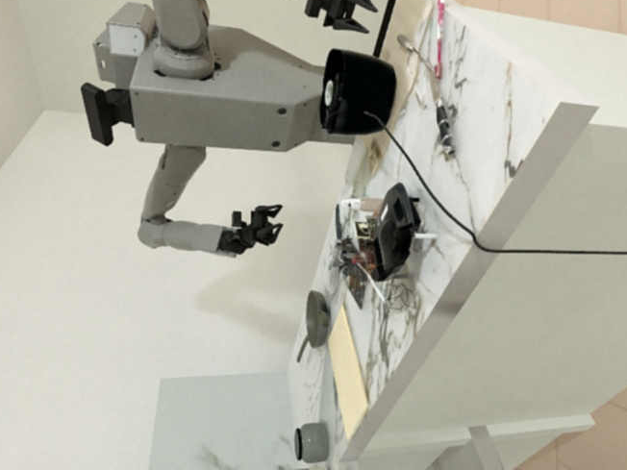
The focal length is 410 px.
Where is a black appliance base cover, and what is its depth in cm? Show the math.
Pixel: (395, 210)
Endpoints: (387, 280), (418, 198)
Size in the image = sqrt((418 - 387)**2 + (280 - 198)**2) = 88 px
True size ~ 17.6 cm
Depth = focal length * true size / size in the image = 410 * 17.6 / 88 = 82.0 cm
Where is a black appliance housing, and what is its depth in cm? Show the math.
Pixel: (368, 78)
Endpoints: (352, 136), (364, 53)
Size in the image = sqrt((364 - 352)**2 + (136 - 53)**2) = 84 px
True size ~ 18.1 cm
Depth = focal length * true size / size in the image = 410 * 18.1 / 84 = 88.3 cm
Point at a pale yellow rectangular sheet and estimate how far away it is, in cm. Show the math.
Pixel: (348, 396)
Endpoints: (336, 319), (358, 426)
Size in the image = sqrt((358 - 336)**2 + (426 - 319)**2) = 109 px
True size ~ 30.8 cm
Depth = focal length * true size / size in the image = 410 * 30.8 / 109 = 115.9 cm
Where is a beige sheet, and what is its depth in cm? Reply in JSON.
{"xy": [413, 19], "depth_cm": 88.9}
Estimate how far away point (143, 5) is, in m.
1.221
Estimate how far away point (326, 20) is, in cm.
93.9
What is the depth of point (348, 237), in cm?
121.2
